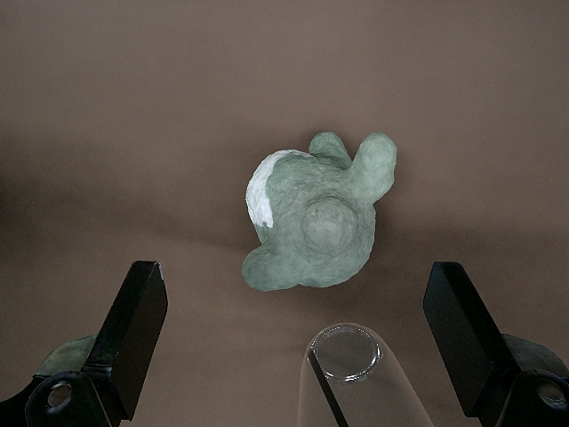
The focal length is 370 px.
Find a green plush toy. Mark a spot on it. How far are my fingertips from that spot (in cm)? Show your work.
Where the fingertips would meet: at (300, 259), depth ≈ 12.9 cm
Green plush toy: at (312, 193), depth ≈ 17.9 cm
Forward = object depth − fingertip depth = 17.9 − 12.9 = 5.0 cm
Right of the fingertips ≈ 0.8 cm
Down from the fingertips ≈ -2.6 cm
Distance = √(forward² + right² + down²) = √(5.0² + 0.8² + (-2.6)²) = 5.7 cm
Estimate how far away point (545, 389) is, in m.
0.07
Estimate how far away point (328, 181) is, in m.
0.18
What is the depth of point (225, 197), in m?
0.26
